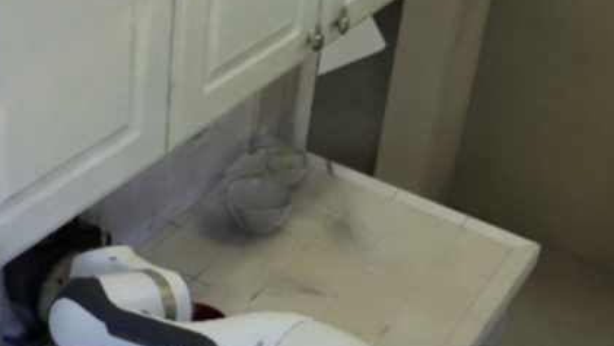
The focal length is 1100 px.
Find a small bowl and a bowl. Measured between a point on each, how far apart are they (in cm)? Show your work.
Small bowl: at (277, 164), depth ≈ 228.4 cm
Bowl: at (254, 200), depth ≈ 215.5 cm
Difference across the image ≈ 8.2 cm
Depth difference = 228.4 − 215.5 = 12.9 cm
Straight-line distance = √(difference across the image² + depth difference²) = √(8.2² + 12.9²) = 15.3 cm
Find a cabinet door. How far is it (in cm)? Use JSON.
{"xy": [56, 88], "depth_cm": 114.6}
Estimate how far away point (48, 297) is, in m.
1.685
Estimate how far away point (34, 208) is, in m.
1.187
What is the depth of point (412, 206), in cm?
224.0
